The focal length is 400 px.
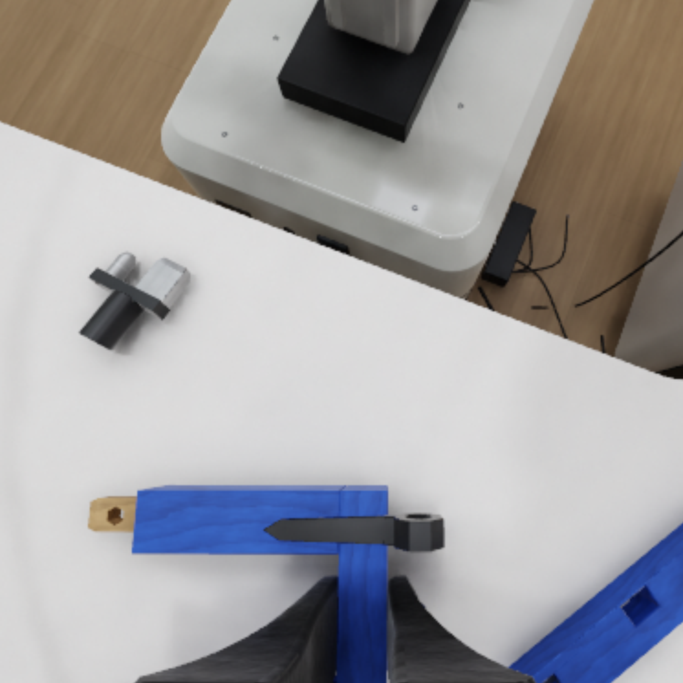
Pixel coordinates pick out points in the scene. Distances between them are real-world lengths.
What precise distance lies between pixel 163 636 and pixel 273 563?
0.04 metres

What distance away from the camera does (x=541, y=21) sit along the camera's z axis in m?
0.58

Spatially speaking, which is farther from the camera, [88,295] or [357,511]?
[88,295]

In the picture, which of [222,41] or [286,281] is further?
[222,41]

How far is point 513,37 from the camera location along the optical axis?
57.8 centimetres

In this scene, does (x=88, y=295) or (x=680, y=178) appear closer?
(x=88, y=295)

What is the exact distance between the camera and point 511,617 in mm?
117

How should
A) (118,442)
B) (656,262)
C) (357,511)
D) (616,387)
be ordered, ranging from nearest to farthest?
(357,511), (616,387), (118,442), (656,262)

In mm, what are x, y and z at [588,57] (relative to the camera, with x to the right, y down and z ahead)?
(646, -705, 1032)

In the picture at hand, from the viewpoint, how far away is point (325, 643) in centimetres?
9.1

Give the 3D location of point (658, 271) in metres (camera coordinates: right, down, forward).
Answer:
(0.601, -0.121, 0.686)

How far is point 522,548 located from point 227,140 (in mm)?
610

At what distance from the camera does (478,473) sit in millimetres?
132

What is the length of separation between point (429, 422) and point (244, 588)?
0.09 meters

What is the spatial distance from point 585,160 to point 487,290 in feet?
1.36

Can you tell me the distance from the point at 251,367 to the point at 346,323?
40 mm

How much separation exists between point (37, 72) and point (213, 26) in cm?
46.2

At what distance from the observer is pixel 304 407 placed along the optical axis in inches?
5.84

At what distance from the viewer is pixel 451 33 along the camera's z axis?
57.0 centimetres

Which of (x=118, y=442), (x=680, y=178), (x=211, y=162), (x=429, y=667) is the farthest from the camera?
(x=680, y=178)

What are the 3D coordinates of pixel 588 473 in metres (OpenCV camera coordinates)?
(0.090, 0.049, 0.126)

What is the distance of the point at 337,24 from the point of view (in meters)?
0.55

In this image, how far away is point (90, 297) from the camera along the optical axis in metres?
0.17
